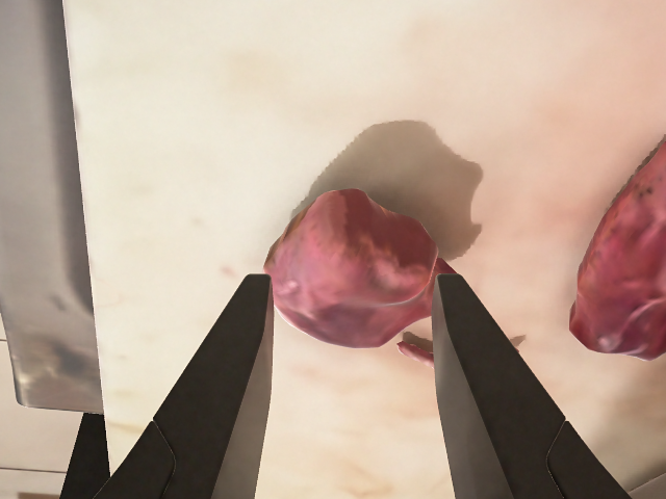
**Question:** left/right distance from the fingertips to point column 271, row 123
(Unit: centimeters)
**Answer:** Left by 2.0 centimeters.

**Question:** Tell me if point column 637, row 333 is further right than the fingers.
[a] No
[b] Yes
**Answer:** b

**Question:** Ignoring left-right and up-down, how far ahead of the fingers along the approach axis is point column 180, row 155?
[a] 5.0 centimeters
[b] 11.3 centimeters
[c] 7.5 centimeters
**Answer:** c

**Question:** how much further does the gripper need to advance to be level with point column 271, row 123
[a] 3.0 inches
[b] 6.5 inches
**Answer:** a

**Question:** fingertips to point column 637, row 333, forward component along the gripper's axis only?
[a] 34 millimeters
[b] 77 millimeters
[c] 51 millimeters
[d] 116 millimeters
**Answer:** c

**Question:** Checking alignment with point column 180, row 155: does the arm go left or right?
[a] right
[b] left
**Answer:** b

